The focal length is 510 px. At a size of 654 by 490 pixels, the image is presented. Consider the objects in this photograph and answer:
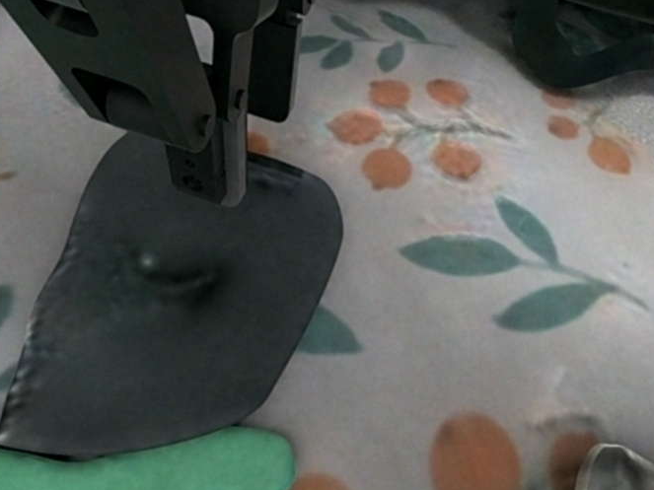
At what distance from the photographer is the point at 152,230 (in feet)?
0.565

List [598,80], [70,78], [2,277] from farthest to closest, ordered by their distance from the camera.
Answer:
[598,80], [2,277], [70,78]

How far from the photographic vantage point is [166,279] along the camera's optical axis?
0.533 ft

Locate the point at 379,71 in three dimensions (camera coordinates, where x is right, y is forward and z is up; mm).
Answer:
(25, 243, 82)

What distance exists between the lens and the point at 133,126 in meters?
0.106

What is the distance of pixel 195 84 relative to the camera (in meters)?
0.097

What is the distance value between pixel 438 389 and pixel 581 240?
0.090m

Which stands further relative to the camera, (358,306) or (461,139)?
(461,139)

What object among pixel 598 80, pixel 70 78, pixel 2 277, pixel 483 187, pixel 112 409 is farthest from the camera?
pixel 598 80

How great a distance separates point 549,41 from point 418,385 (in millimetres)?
188

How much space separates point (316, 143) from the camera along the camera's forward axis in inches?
8.27

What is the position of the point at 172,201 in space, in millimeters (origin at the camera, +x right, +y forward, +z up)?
(-55, 180, 15)

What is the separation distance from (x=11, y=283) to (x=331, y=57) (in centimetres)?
16.7

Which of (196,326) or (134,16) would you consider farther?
(196,326)

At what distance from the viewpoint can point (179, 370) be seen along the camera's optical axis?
0.479ft

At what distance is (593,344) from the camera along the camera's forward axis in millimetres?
173

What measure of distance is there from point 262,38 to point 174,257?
7.6 cm

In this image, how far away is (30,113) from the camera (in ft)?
0.653

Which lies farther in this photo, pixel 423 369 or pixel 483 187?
pixel 483 187

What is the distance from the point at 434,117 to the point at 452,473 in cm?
14.9

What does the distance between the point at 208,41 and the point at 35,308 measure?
0.147 m

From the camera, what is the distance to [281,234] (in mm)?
178

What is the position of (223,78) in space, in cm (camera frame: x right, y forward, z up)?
(-2.3, 11.4, 3.7)
